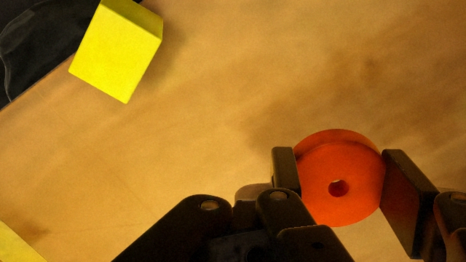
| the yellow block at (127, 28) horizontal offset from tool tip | Left 8 cm. |
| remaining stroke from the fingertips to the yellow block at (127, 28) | 4 cm. |
